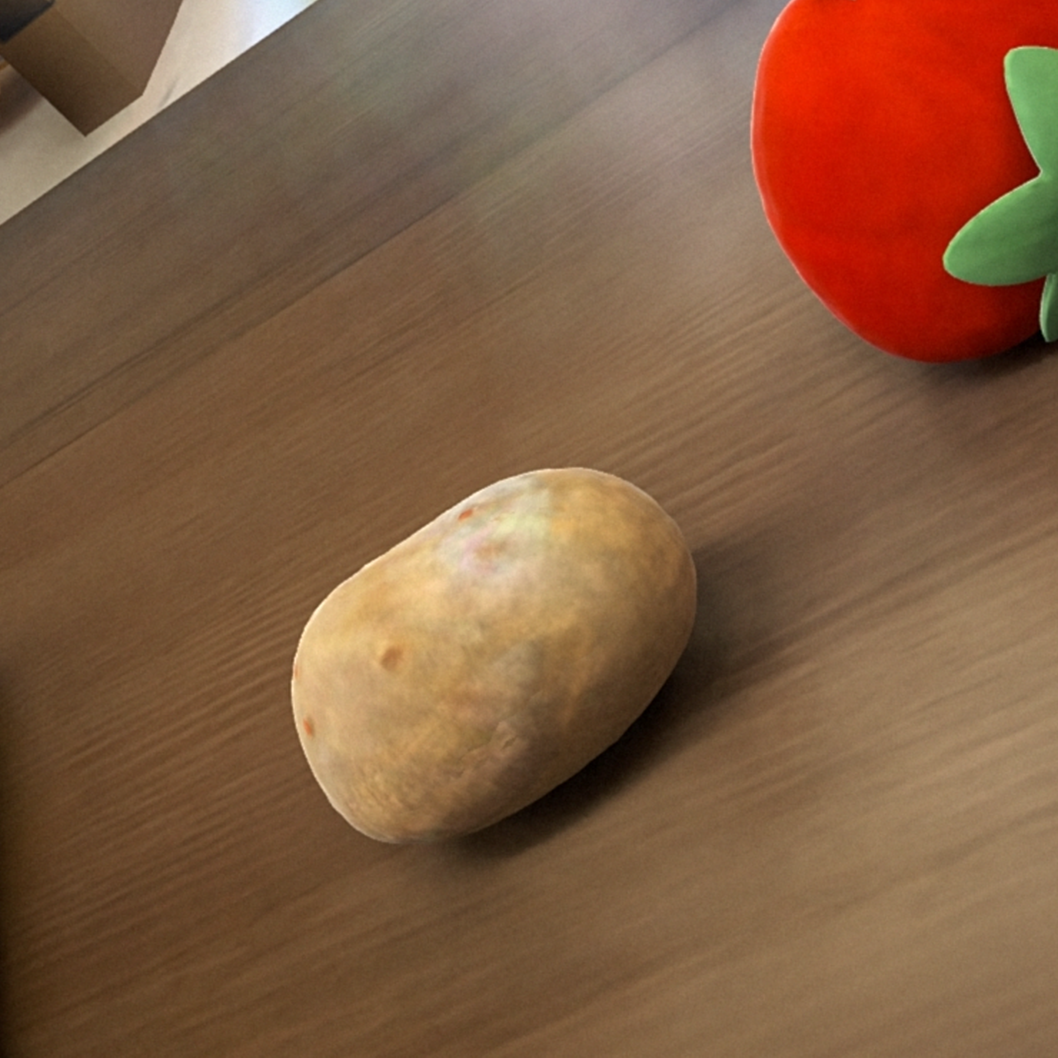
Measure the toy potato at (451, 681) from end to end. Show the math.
Actual size ≈ 5.5 cm
Edges: (314, 774), (680, 529)
Size in pixels = √((680 − 314)² + (774 − 529)²) = 440 px
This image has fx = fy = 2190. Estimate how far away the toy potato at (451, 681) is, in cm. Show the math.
Distance from the camera = focal length × actual size ÷ size in pixels = 2190 × 5.5 ÷ 440 = 27.4 cm
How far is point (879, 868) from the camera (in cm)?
23.8
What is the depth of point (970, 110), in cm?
25.7
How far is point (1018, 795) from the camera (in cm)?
23.2
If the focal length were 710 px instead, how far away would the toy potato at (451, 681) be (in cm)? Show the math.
Distance from the camera = focal length × actual size ÷ size in pixels = 710 × 5.5 ÷ 440 = 8.9 cm
